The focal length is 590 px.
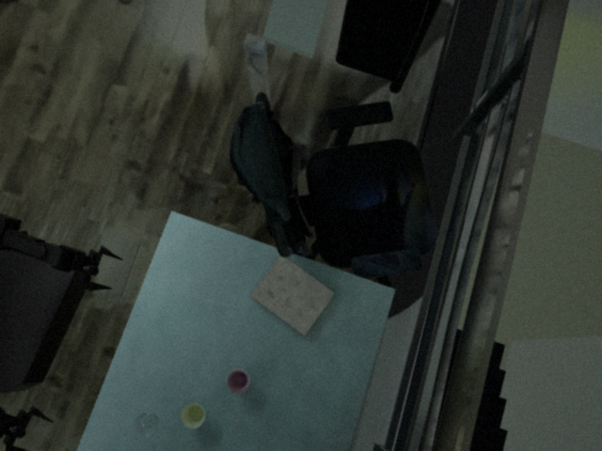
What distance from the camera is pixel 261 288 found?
190.3 cm

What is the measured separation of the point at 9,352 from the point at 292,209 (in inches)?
51.79

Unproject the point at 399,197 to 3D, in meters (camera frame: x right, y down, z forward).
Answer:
(0.393, -0.111, 2.340)

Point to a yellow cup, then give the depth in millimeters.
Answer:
(196, 420), 1843 millimeters

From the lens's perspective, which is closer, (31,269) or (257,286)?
(257,286)

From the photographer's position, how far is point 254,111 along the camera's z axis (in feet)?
5.42

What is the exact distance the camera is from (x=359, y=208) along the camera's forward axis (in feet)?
7.61

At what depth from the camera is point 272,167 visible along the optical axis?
5.349 feet

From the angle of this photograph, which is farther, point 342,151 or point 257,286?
point 342,151

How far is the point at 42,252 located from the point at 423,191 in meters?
1.42

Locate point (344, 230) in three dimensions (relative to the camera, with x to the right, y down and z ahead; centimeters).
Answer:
(17.2, 2.0, 230.0)

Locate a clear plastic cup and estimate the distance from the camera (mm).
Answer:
(141, 423), 1829 mm

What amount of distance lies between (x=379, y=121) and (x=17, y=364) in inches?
67.75

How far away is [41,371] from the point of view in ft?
8.12

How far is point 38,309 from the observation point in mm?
2397

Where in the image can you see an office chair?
(352, 187)

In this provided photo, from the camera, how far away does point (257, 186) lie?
158.3 cm

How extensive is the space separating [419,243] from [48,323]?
60.46 inches

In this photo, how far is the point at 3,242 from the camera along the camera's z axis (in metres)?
1.83

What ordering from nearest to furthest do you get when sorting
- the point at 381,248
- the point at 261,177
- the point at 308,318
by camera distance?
1. the point at 261,177
2. the point at 308,318
3. the point at 381,248

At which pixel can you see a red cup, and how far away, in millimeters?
(242, 381), 1874 millimeters

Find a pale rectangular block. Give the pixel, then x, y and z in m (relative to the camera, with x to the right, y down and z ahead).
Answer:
(280,295), at (-0.066, 0.228, 1.901)
